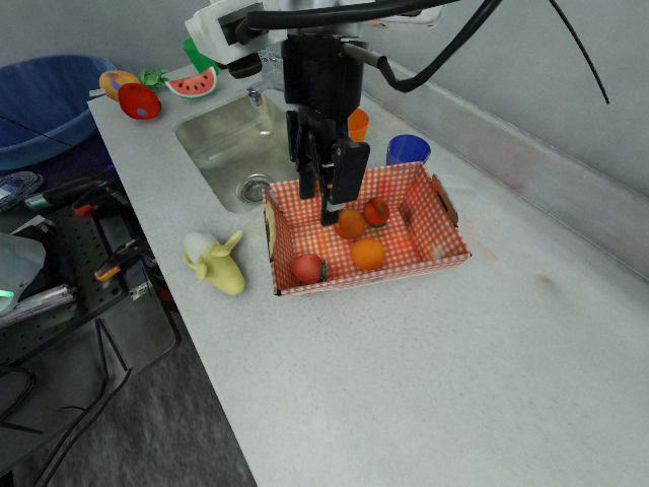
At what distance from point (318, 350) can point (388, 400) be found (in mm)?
112

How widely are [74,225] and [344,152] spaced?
659mm

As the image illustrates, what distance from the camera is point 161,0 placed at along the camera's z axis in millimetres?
784

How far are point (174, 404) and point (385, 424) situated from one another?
1.184 metres

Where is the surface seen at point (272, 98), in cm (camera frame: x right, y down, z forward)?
(-14.5, -40.0, 62.9)

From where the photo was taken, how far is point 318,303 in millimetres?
365

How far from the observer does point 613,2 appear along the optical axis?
0.268 m

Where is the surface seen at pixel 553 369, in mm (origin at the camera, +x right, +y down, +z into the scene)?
(316, 174, 314)

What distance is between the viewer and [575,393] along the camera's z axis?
11.84 inches

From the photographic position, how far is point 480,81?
0.415 meters

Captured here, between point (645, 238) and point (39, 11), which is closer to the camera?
point (645, 238)

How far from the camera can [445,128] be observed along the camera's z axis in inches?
19.66

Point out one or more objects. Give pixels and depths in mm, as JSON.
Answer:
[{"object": "chrome faucet spout", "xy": [257, 86], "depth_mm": 393}, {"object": "toy watermelon slice", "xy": [184, 88], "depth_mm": 597}, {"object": "orange", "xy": [349, 221], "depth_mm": 386}]

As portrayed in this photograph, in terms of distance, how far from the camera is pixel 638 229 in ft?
1.131

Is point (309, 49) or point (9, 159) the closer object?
point (309, 49)

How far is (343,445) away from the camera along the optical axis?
283mm

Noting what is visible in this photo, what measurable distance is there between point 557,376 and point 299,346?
356 mm
